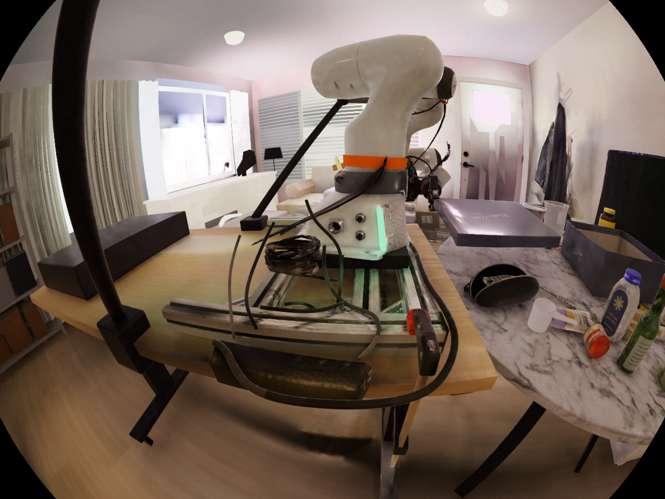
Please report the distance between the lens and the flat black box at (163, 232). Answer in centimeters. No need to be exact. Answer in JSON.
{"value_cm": 70}
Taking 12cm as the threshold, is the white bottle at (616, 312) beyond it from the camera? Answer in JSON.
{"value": true}
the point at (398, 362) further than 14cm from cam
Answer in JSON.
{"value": true}
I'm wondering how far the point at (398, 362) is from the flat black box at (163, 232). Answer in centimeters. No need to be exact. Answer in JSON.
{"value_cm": 77}
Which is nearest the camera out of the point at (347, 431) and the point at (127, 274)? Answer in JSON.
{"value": "point at (127, 274)"}
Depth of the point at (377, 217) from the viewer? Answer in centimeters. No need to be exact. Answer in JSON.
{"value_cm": 41}
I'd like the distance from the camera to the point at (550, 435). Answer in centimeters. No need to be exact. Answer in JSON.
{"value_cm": 61}
